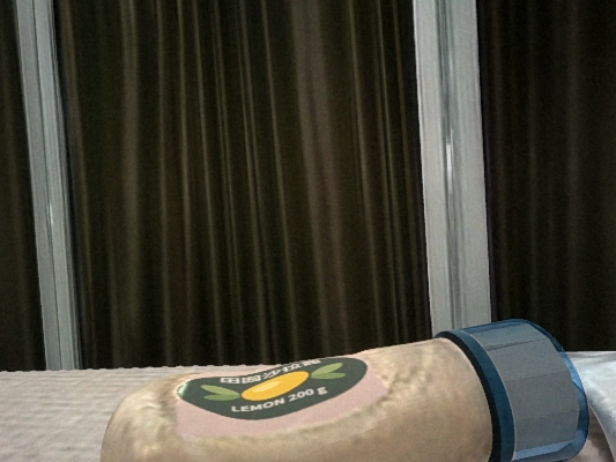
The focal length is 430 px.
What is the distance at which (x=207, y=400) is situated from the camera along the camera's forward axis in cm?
13.5

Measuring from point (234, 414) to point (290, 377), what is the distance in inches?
1.10

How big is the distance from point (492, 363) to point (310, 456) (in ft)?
0.230

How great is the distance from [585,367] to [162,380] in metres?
0.167

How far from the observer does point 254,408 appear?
133 mm

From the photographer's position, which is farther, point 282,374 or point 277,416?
point 282,374

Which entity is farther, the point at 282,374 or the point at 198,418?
the point at 282,374

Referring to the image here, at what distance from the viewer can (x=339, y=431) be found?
0.400 feet

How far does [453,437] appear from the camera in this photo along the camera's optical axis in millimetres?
132

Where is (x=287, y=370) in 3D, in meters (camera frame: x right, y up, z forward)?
(-0.008, -0.053, 0.160)

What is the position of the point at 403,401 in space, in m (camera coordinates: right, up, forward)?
(0.030, -0.054, 0.133)

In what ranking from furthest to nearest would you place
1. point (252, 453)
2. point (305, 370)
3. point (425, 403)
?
point (305, 370)
point (425, 403)
point (252, 453)

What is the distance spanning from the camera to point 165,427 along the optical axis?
0.119m

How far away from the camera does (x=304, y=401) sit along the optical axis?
132mm

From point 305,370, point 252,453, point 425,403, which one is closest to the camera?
point 252,453

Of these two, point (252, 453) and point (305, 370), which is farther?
point (305, 370)

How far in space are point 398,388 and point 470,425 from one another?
25 millimetres

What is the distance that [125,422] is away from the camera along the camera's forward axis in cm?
12.4

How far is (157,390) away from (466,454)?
102 mm

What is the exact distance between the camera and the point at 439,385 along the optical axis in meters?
0.139

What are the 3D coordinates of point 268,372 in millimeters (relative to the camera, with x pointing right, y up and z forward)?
(-15, -55, 164)

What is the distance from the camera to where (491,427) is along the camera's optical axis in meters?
0.138

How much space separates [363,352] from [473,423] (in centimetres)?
4.8
